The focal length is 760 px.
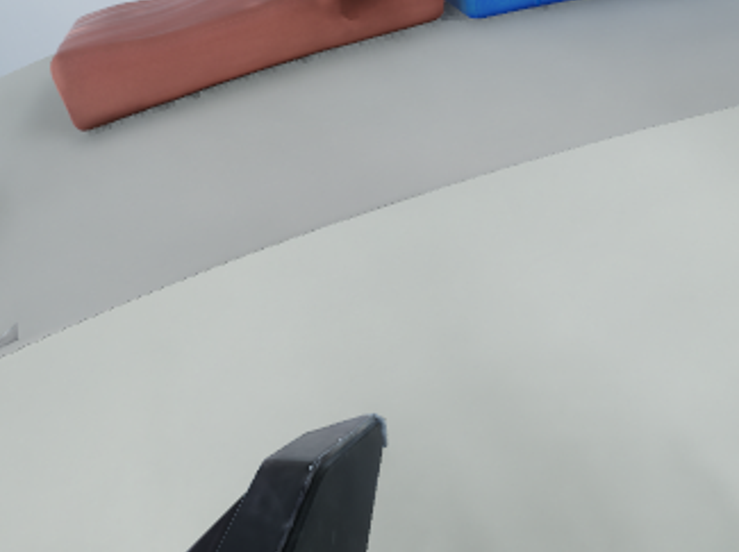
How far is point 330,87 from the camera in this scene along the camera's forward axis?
40.9 cm

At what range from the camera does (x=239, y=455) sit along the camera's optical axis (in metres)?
0.225

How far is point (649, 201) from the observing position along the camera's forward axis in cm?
28.3

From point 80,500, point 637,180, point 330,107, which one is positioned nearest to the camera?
point 80,500

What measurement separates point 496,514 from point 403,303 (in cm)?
9.2

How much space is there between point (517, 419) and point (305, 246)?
0.401 ft

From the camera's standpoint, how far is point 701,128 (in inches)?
12.60

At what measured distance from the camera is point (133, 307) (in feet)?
0.966

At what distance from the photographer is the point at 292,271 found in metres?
0.289

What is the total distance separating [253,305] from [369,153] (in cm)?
10.3

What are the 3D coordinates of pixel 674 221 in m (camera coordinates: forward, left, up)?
(0.271, -0.114, 0.023)

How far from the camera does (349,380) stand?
9.43 inches

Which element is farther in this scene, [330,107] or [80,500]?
[330,107]

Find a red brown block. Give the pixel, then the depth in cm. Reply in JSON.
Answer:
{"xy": [287, 7], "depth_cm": 42.6}

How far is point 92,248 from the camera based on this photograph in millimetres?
335

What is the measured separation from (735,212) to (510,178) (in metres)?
0.093

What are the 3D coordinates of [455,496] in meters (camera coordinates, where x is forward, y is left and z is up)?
(0.198, -0.023, -0.060)
